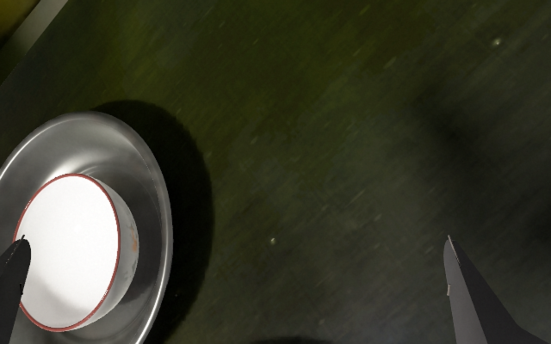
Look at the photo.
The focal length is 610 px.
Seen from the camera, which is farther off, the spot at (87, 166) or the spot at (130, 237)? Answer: The spot at (87, 166)
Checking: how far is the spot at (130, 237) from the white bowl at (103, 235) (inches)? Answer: 1.9 in
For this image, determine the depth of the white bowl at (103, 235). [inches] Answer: 14.4 in
